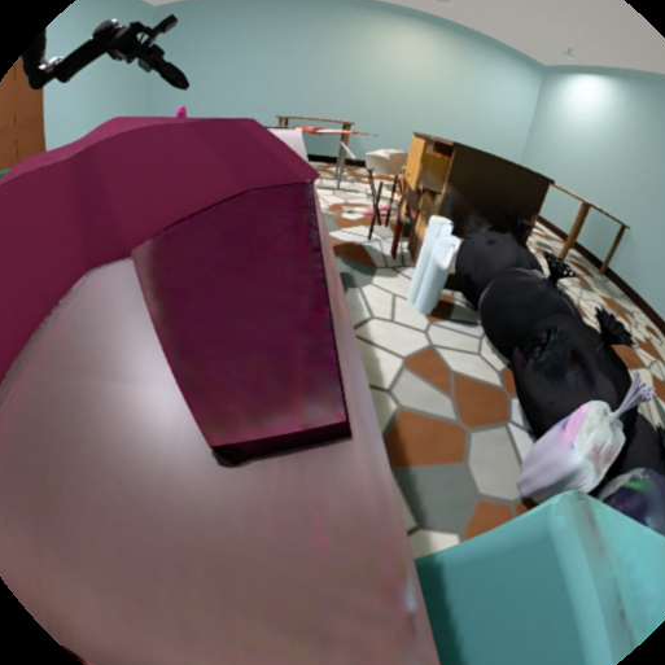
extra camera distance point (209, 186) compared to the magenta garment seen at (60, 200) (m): 0.07
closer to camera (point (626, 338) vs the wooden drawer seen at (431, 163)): point (626, 338)
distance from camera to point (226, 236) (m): 0.12
